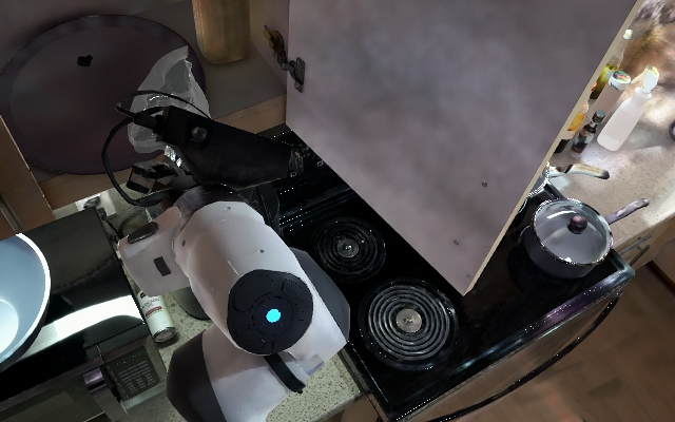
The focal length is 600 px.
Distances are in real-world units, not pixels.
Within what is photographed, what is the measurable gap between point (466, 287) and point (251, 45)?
529 mm

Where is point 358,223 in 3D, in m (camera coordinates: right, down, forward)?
(0.053, 0.031, 1.545)

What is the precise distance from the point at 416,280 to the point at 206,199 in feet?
3.21

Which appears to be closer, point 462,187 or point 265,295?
point 265,295

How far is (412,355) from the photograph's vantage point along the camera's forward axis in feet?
4.42

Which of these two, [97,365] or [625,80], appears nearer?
[97,365]

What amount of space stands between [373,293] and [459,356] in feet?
0.79

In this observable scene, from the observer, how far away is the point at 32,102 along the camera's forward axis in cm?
88.0

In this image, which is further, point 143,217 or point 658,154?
point 658,154

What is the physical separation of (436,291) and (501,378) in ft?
1.34

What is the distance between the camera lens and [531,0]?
0.52 meters

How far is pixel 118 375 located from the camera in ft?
3.76

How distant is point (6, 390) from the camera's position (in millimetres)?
1020

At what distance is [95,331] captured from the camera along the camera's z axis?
1.09 meters

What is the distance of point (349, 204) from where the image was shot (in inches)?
62.26

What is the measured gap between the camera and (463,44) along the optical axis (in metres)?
0.60

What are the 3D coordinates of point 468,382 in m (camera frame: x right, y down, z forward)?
(0.298, 0.389, 1.369)
